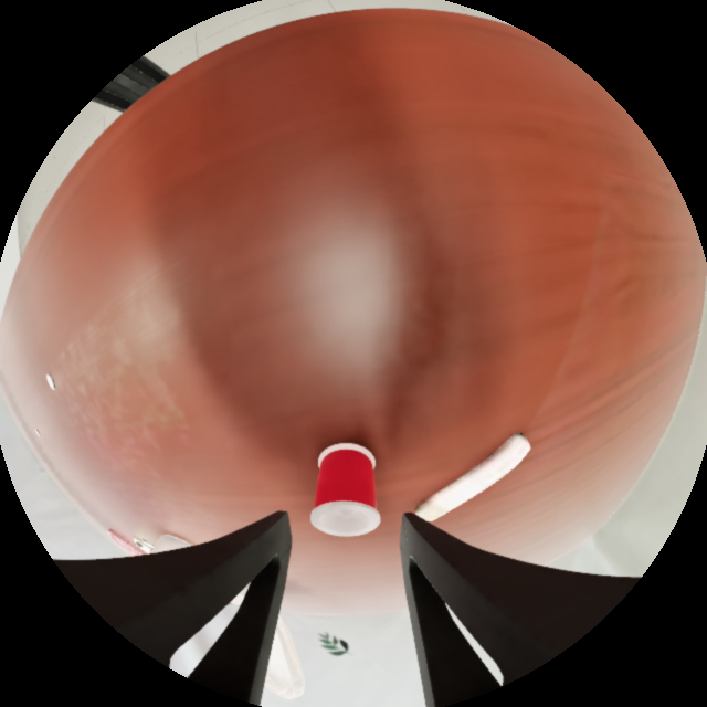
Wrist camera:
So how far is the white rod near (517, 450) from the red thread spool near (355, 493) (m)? 0.073 m
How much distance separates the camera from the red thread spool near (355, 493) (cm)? 6.9 cm
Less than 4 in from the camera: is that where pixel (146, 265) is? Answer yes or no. yes
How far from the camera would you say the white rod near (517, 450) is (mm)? 88 mm
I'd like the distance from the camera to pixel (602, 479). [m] 0.126 m
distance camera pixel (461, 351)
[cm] 7.6 cm
